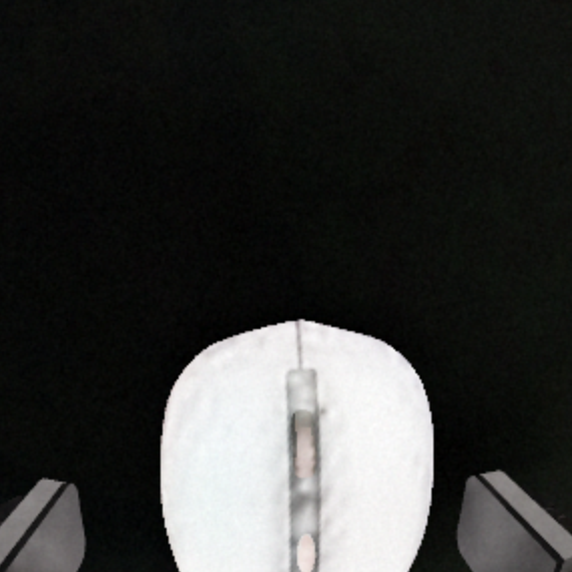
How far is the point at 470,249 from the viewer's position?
0.380 feet

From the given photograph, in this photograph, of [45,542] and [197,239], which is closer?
[45,542]

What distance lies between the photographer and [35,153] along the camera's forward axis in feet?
0.351

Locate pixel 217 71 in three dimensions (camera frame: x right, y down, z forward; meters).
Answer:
(-0.017, -0.053, 0.107)

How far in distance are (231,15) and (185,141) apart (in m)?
0.035

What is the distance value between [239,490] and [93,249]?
2.64 inches

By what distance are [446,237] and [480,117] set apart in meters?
0.033

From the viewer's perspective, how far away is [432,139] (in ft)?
0.366

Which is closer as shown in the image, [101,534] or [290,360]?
[290,360]

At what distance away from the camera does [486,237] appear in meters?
0.116

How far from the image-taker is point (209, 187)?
0.362 feet

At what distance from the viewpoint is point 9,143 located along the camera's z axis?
106 mm

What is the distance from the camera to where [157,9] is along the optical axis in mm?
104

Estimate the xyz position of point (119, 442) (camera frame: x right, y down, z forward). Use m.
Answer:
(-0.043, 0.044, 0.118)

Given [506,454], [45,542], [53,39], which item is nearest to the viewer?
[45,542]

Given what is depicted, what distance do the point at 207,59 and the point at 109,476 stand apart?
0.115m

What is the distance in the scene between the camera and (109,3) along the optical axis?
0.103 metres
